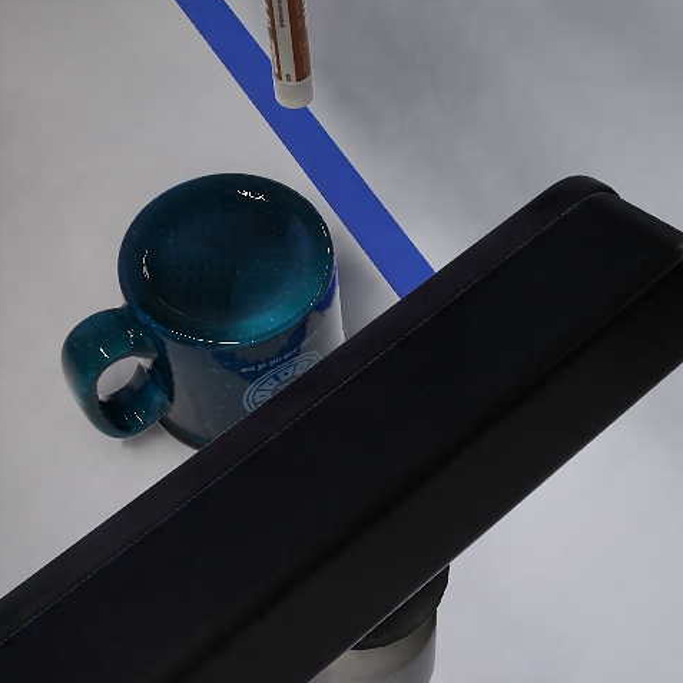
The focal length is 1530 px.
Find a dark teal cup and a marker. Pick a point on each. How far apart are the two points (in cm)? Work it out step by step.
Dark teal cup: pixel (189, 262), depth ≈ 67.4 cm
Marker: pixel (298, 73), depth ≈ 66.0 cm
Gap in the image plane ≈ 9.4 cm
Depth gap = 67.4 − 66.0 = 1.4 cm
Straight-line distance = √(gap in the image plane² + depth gap²) = √(9.4² + 1.4²) = 9.5 cm
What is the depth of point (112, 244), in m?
0.79
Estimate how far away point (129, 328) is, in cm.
66.4
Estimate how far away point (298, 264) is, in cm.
67.4
